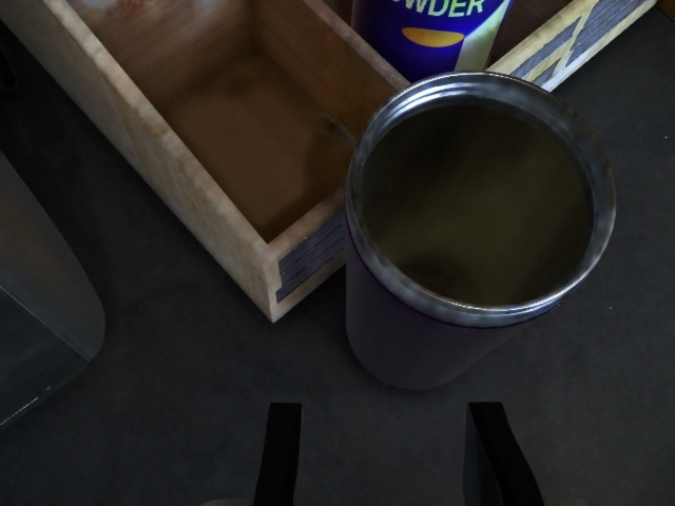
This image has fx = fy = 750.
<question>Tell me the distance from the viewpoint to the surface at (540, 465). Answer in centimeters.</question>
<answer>About 35.5 centimeters</answer>
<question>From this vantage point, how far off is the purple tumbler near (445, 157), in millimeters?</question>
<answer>About 287 millimeters</answer>
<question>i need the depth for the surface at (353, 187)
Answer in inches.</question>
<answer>About 8.9 inches</answer>
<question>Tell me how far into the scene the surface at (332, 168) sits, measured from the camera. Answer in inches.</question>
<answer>About 15.6 inches</answer>
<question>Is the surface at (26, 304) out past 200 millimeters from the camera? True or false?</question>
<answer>True</answer>
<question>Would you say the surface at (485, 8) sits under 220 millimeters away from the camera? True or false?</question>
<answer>False</answer>
